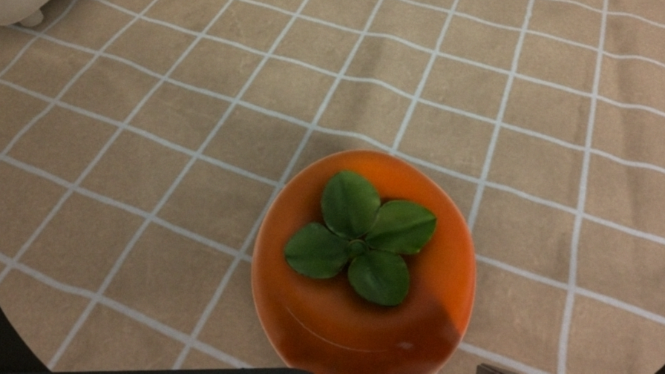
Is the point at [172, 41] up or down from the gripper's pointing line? up
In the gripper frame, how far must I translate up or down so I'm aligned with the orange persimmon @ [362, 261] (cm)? up by 3.5
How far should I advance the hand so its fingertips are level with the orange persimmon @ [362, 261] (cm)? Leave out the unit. 1.5
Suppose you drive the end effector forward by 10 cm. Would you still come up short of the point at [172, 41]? yes
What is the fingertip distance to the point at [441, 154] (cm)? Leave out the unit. 11.8
